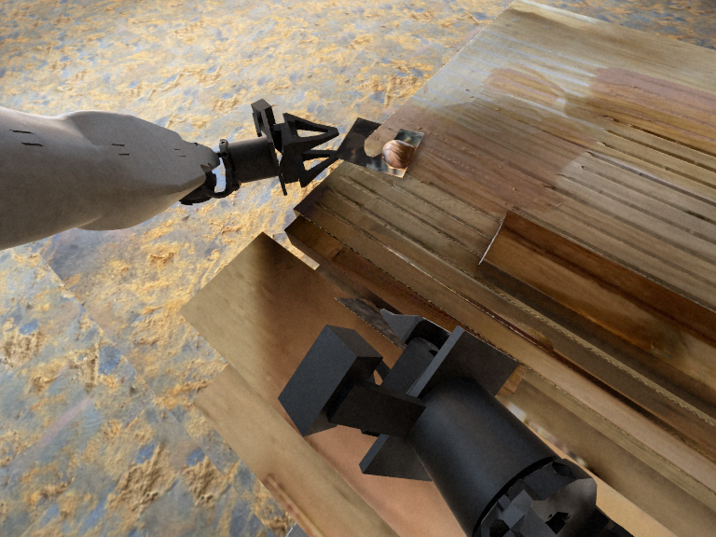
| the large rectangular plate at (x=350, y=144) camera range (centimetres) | 44.9 |
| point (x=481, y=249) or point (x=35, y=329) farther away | point (x=35, y=329) |
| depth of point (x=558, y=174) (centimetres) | 40.3 |
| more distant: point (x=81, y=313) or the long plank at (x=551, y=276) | point (x=81, y=313) |
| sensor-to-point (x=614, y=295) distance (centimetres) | 30.2 |
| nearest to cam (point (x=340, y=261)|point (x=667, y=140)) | point (x=340, y=261) |
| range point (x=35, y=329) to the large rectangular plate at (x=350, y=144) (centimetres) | 151.9 |
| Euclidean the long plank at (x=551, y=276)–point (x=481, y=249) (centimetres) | 8.0 |
